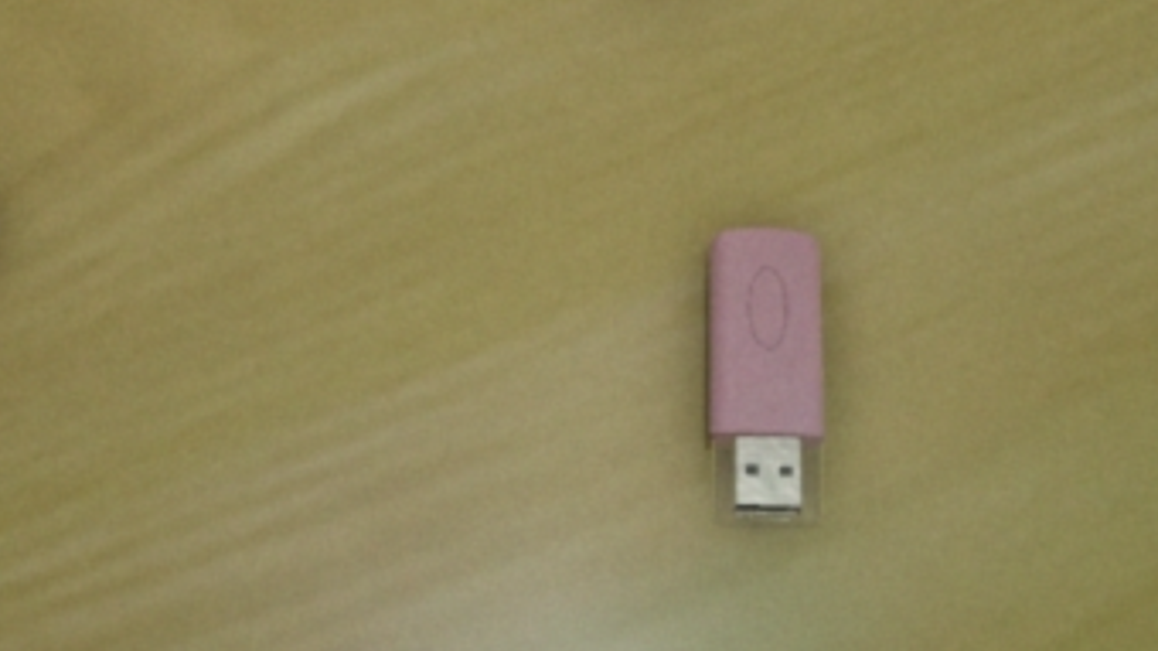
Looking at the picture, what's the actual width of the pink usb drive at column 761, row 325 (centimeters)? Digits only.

1.9

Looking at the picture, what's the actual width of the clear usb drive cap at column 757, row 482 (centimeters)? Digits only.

1.9

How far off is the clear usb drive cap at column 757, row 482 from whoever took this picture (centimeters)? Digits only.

41.7

